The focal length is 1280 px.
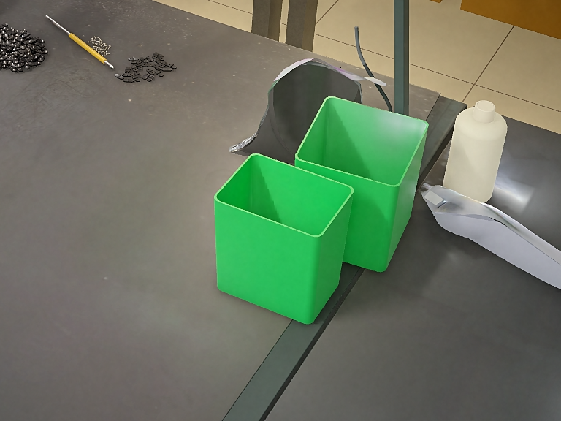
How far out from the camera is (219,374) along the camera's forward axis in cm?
202.0

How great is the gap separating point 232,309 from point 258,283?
6.8cm

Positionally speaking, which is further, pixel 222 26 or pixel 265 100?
pixel 222 26

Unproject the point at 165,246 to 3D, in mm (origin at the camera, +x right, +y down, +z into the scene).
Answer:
(-202, 63, 2245)

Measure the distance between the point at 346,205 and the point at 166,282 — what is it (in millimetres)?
346

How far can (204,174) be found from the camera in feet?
7.913

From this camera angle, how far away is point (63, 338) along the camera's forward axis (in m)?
2.055

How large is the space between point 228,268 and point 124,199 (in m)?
0.314

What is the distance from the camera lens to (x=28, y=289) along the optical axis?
2.134 metres

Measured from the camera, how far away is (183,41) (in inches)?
108.88

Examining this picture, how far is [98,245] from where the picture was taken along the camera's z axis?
7.330ft

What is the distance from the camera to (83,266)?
218.9 cm

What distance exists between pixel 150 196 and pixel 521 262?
680mm

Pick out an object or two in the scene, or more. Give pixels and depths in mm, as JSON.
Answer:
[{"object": "green crate", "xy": [290, 240], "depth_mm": 2014}, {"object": "plastic bag", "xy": [472, 225], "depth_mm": 2240}, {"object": "white bottle", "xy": [470, 151], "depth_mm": 2324}, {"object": "yellow rod", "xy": [96, 53], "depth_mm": 2682}]

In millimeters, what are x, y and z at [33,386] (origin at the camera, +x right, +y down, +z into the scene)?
(-381, 271, 1971)

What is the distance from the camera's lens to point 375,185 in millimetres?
2109

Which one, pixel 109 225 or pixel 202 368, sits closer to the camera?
pixel 202 368
